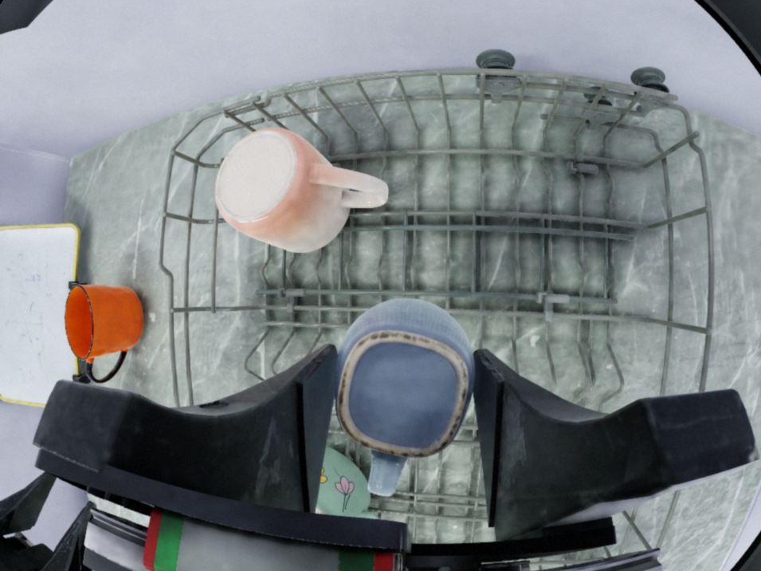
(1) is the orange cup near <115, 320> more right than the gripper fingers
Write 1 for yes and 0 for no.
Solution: 0
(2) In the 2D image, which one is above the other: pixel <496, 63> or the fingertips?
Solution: pixel <496, 63>
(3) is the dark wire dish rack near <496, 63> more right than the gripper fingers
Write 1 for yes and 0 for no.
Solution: 1
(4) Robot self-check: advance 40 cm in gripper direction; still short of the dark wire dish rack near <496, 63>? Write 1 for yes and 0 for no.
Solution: 0
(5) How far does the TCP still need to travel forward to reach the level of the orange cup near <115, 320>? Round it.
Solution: 0.11 m
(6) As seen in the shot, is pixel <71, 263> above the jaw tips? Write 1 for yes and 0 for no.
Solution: 1
